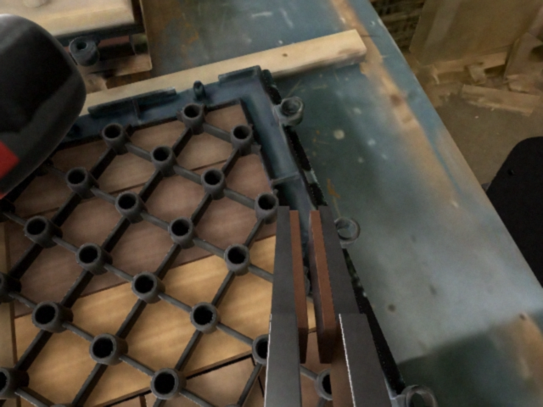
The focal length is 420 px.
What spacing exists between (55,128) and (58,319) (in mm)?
83

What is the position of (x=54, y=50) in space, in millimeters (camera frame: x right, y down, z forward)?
(-94, -66, 182)

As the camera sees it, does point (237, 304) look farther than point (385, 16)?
No

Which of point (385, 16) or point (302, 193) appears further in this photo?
point (385, 16)

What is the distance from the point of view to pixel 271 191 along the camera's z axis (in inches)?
8.30

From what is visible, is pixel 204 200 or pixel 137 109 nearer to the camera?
pixel 204 200

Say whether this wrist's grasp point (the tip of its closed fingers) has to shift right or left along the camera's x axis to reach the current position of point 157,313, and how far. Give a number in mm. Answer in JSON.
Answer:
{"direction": "left", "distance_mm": 61}

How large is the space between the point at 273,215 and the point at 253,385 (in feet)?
0.243

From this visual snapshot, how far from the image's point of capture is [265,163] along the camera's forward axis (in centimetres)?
21.7

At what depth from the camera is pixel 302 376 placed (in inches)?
6.92

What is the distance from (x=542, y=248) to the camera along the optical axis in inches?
28.14

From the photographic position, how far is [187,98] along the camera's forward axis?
0.235m

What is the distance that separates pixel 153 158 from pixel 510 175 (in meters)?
0.756

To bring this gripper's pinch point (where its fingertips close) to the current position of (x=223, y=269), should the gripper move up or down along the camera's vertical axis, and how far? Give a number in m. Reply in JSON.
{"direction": "down", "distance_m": 0.023}

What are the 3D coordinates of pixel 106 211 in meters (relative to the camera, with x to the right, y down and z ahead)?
(-0.082, 0.004, 0.208)

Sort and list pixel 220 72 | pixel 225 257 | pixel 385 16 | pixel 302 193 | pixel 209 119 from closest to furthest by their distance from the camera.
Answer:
pixel 225 257, pixel 302 193, pixel 209 119, pixel 220 72, pixel 385 16

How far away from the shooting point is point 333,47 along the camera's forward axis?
0.275m

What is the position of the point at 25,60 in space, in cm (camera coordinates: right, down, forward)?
(-10.1, -5.9, 17.3)

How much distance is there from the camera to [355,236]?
0.188 meters

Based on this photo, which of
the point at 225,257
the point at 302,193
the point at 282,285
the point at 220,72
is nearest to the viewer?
the point at 282,285

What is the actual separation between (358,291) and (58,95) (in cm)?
16.1

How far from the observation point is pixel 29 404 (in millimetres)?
171

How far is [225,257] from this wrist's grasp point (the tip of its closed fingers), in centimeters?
5.6

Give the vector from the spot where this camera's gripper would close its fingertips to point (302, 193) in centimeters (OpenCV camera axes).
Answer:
(0.5, -1.3, 6.9)

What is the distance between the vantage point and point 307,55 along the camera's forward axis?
0.891 feet

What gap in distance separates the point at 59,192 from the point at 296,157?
0.121 meters

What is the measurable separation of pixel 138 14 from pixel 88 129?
3.09 inches
